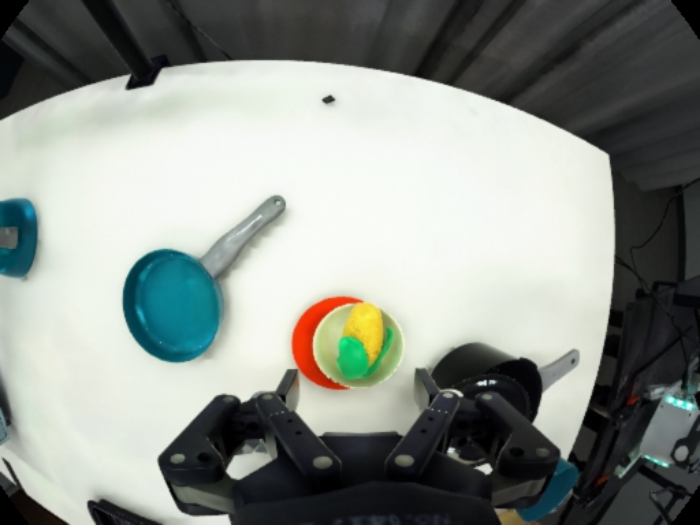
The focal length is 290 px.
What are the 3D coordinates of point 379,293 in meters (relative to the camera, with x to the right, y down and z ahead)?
(0.030, 0.031, 0.287)

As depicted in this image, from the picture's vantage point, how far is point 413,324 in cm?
29.2

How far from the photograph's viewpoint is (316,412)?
282 mm

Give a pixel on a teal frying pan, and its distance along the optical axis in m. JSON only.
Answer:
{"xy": [160, 298], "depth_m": 0.256}

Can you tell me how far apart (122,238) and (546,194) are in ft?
1.73

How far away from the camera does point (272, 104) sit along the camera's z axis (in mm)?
269

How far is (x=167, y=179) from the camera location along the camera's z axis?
0.26m

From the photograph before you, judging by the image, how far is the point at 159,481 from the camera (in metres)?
0.26

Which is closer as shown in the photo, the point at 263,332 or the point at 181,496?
the point at 181,496

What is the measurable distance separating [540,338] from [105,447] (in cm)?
64.3

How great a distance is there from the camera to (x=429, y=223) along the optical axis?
29.2cm

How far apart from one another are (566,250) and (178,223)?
0.49 m

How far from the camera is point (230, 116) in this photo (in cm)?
26.3

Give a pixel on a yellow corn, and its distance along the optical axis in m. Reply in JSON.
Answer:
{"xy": [369, 345], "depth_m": 0.230}

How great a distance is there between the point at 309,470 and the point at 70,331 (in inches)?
15.62

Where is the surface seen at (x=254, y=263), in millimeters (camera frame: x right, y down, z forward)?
(-94, 1, 271)

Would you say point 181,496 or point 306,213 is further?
point 306,213

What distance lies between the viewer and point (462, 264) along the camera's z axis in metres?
0.30

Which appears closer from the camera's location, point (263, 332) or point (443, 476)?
point (443, 476)
